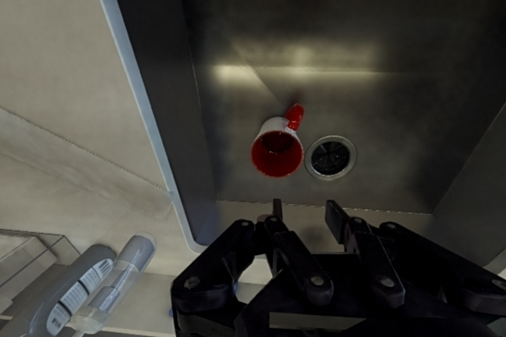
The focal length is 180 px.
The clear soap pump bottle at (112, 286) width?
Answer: The clear soap pump bottle at (112, 286) is roughly 1.9 inches across.
